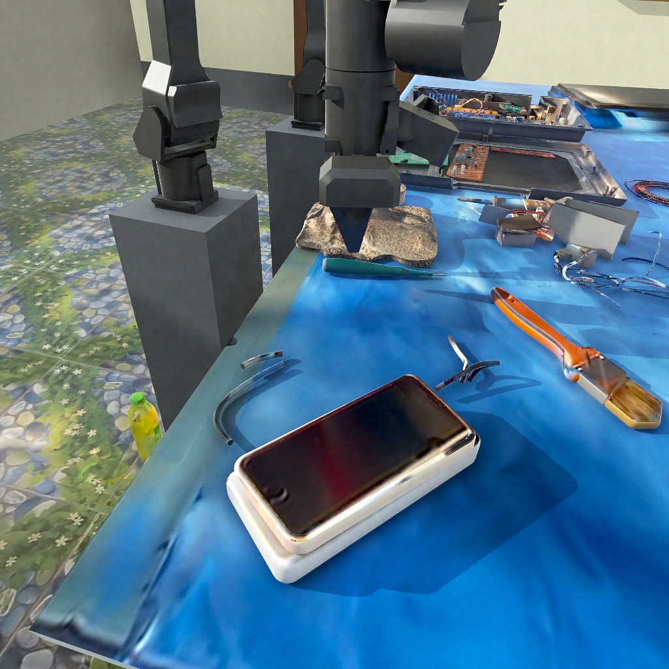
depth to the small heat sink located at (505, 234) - 562 mm
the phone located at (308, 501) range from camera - 251 mm
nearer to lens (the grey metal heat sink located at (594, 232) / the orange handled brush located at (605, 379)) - the orange handled brush
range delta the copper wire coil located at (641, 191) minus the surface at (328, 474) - 454 mm
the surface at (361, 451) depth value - 278 mm
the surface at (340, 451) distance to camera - 278 mm
